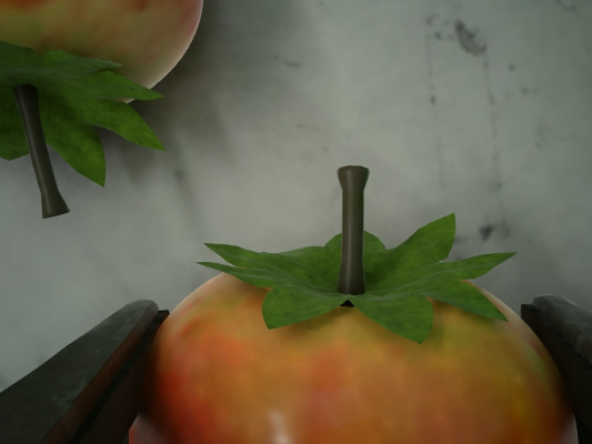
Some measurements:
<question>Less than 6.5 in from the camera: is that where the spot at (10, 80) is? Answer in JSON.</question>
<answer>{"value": true}</answer>
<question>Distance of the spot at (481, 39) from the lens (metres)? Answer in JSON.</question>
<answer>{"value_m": 0.147}</answer>
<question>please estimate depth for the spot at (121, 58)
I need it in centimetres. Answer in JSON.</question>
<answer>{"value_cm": 11.3}</answer>
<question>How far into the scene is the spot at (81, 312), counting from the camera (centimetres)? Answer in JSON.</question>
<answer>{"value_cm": 14.4}</answer>
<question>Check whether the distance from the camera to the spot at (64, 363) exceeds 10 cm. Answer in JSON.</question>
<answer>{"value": false}</answer>
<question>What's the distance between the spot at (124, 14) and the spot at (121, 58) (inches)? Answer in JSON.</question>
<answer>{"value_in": 0.3}</answer>
